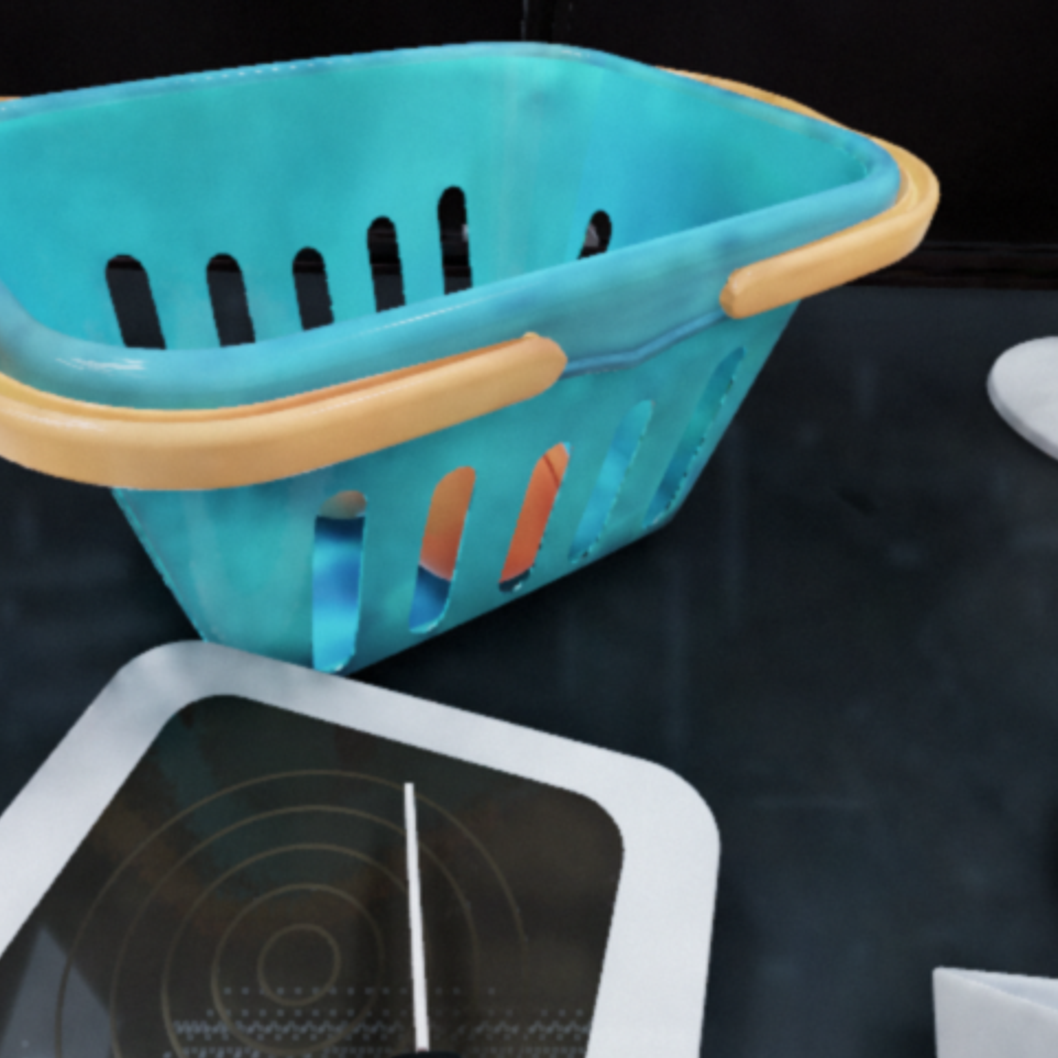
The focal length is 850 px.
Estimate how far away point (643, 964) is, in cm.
16.8
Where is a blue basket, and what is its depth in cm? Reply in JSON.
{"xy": [223, 425], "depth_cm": 13.6}
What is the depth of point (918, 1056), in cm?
18.8
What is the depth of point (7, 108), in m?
0.239
